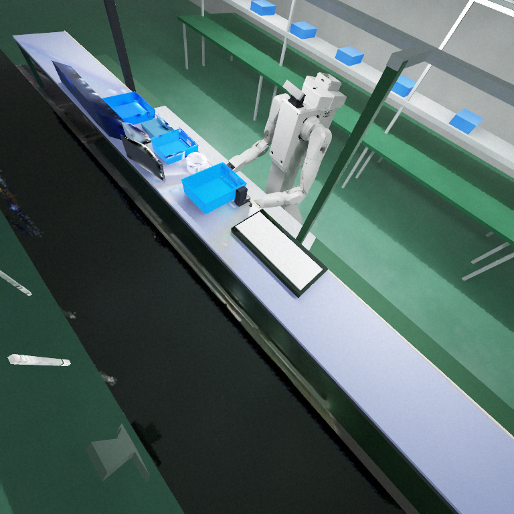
Taking depth into account, the blue plastic bin located at 209,189 and the white label roll located at 195,157 are 27 centimetres apart.
The blue plastic bin located at 209,189 has a width of 33 centimetres.
At its longest, the white rectangular panel measures roughly 50 centimetres.
The straight-line distance between the white rectangular panel located at 286,264 and the dark green tray located at 264,260 is 12 centimetres.
